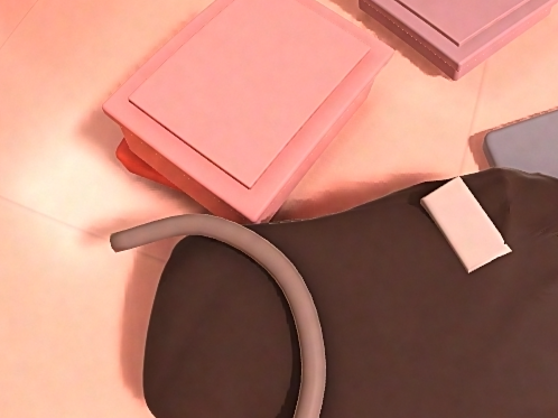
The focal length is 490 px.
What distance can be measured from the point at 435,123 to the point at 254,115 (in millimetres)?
112

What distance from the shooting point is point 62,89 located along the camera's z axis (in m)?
0.342

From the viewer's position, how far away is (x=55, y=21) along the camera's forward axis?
0.383 m

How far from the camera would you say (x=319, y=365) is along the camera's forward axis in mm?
169

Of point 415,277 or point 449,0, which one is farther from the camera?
point 449,0

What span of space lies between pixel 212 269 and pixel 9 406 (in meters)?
0.169

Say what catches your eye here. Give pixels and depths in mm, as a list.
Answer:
- dark brown bag [391, 384]: 167 mm
- pink box [256, 57]: 229 mm

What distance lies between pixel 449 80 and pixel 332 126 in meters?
0.104

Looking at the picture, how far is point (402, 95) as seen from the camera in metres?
0.281

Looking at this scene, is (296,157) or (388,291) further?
(296,157)

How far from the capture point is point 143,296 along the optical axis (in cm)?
25.9

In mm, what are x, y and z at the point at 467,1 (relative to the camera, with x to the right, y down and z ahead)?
(113, -131, 272)

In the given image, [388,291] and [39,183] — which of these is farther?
[39,183]

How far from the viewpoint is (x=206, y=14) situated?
0.240 m

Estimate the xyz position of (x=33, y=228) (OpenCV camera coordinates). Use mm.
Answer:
(-161, 12, 294)

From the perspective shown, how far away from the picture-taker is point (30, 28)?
38.8 cm

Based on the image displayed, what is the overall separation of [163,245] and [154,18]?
0.188m

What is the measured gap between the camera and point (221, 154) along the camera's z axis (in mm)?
211
